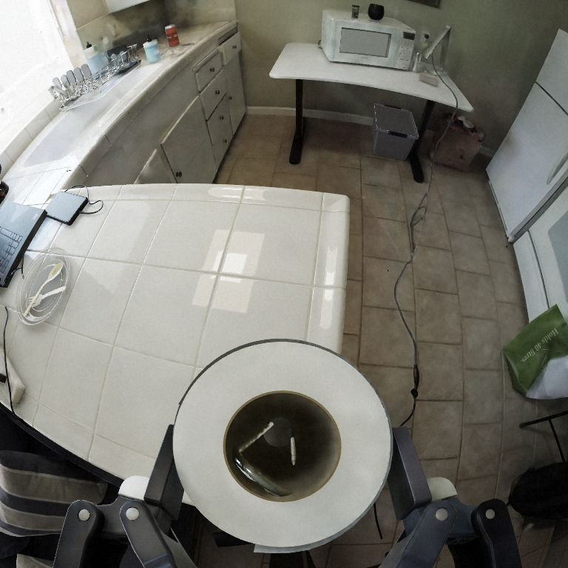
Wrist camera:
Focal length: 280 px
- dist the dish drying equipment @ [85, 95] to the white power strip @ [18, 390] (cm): 136
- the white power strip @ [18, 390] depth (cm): 33
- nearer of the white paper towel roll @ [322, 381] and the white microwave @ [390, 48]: white paper towel roll
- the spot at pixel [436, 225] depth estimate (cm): 163
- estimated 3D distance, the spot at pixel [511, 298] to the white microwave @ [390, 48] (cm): 173
